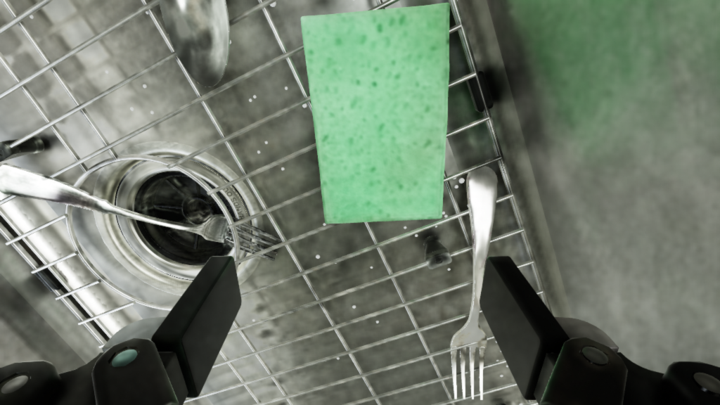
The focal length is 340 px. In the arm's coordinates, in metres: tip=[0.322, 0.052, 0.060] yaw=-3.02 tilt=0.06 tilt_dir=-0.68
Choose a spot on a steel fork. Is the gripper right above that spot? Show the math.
Steel fork: pixel (479, 214)
Where the gripper would land: (365, 185)
Offset right in the picture ≈ 0.074 m
Offset up in the picture ≈ -0.021 m
Picture right, in the arm's axes = (cos(yaw), sin(yaw)) = (cos(-3.02), sin(-3.02)) = (-0.993, -0.121)
Picture up, in the arm's axes = (-sin(yaw), cos(yaw)) = (0.121, -0.993)
Move = offset right · picture right + offset up · picture up = 0.074 · (-0.993, -0.121) + (-0.021) · (0.121, -0.993) = (-0.076, 0.012) m
New position = tip + move = (0.322, 0.052) + (-0.076, 0.012) = (0.246, 0.064) m
Length of the move = √((-0.076)² + 0.012²) = 0.077 m
Lined up (within 0.02 m)? 0.077 ≥ 0.02, so no
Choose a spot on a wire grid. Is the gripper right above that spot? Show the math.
Wire grid: pixel (481, 93)
Where the gripper would land: (365, 185)
Offset right in the picture ≈ 0.068 m
Offset up in the picture ≈ 0.053 m
Picture right, in the arm's axes = (cos(yaw), sin(yaw)) = (cos(-3.02), sin(-3.02)) = (-0.993, -0.121)
Picture up, in the arm's axes = (-sin(yaw), cos(yaw)) = (0.121, -0.993)
Move = offset right · picture right + offset up · picture up = 0.068 · (-0.993, -0.121) + 0.053 · (0.121, -0.993) = (-0.061, -0.061) m
New position = tip + move = (0.322, 0.052) + (-0.061, -0.061) = (0.261, -0.009) m
Length of the move = √((-0.061)² + (-0.061)²) = 0.086 m
Lined up (within 0.02 m)? 0.086 ≥ 0.02, so no
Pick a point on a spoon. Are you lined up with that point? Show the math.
Spoon: pixel (184, 25)
Where the gripper would land: (365, 185)
Offset right in the picture ≈ -0.102 m
Offset up in the picture ≈ 0.088 m
Picture right, in the arm's axes = (cos(yaw), sin(yaw)) = (cos(-3.02), sin(-3.02)) = (-0.993, -0.121)
Picture up, in the arm's axes = (-sin(yaw), cos(yaw)) = (0.121, -0.993)
Move = offset right · picture right + offset up · picture up = -0.102 · (-0.993, -0.121) + 0.088 · (0.121, -0.993) = (0.112, -0.075) m
New position = tip + move = (0.322, 0.052) + (0.112, -0.075) = (0.434, -0.023) m
Length of the move = √(0.112² + (-0.075)²) = 0.135 m
Lined up (within 0.02 m)? 0.135 ≥ 0.02, so no
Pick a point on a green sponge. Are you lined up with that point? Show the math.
Green sponge: pixel (369, 117)
Where the gripper would land: (365, 185)
Offset right in the picture ≈ 0.002 m
Offset up in the picture ≈ 0.041 m
Picture right, in the arm's axes = (cos(yaw), sin(yaw)) = (cos(-3.02), sin(-3.02)) = (-0.993, -0.121)
Picture up, in the arm's axes = (-sin(yaw), cos(yaw)) = (0.121, -0.993)
Move = offset right · picture right + offset up · picture up = 0.002 · (-0.993, -0.121) + 0.041 · (0.121, -0.993) = (0.003, -0.041) m
New position = tip + move = (0.322, 0.052) + (0.003, -0.041) = (0.325, 0.011) m
Length of the move = √(0.003² + (-0.041)²) = 0.041 m
Lined up (within 0.02 m)? 0.041 ≥ 0.02, so no
